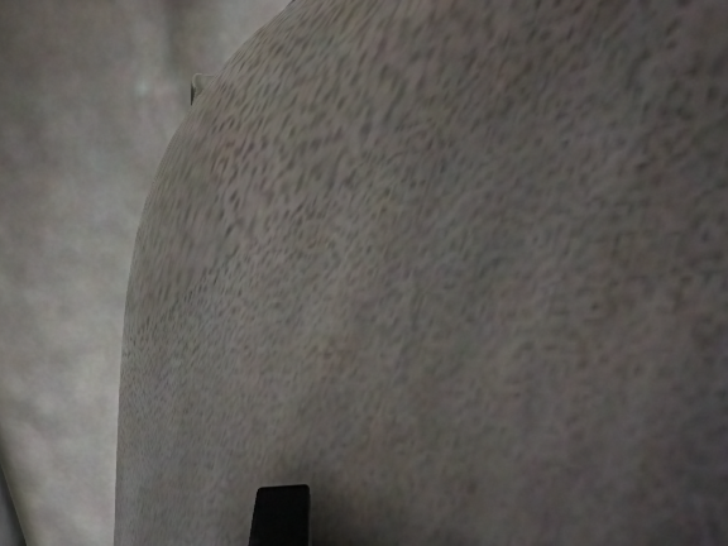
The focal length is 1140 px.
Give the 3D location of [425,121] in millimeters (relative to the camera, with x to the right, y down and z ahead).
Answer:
(9, -22, 168)

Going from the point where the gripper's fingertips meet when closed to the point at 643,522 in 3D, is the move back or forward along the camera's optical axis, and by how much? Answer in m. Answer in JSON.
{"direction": "back", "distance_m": 0.044}

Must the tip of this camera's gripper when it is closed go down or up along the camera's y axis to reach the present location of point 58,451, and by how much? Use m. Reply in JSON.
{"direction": "down", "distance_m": 0.058}

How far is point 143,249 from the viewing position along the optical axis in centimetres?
29.3

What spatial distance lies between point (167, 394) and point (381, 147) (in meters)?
0.079

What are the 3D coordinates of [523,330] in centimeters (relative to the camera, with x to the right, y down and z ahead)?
(2.0, 0.7, 13.9)

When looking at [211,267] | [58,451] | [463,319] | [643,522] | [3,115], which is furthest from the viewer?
[58,451]

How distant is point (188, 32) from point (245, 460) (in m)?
0.389

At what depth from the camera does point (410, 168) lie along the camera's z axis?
0.168 m

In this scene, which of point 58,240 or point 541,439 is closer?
point 541,439

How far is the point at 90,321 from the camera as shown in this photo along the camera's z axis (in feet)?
1.837

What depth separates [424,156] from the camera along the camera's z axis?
0.544 feet

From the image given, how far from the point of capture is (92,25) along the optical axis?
52.2 centimetres

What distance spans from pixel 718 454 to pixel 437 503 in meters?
0.037

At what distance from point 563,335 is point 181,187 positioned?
0.498 feet

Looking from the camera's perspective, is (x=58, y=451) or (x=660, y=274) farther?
(x=58, y=451)

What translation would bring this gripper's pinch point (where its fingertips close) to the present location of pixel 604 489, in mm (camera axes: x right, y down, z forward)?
(-3, -10, -41)

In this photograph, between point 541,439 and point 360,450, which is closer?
point 541,439

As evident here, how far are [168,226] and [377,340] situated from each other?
119 mm

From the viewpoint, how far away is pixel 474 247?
5.90 inches

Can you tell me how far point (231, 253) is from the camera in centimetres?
21.7

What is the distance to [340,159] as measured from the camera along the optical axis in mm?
188

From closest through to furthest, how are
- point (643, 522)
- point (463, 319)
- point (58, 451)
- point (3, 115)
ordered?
point (643, 522)
point (463, 319)
point (3, 115)
point (58, 451)

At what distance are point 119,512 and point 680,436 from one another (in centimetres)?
16.7

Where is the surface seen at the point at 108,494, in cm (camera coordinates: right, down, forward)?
(-13.5, 11.7, 59.8)

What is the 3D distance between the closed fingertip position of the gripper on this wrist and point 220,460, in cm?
5.7

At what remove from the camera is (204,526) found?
0.608 ft
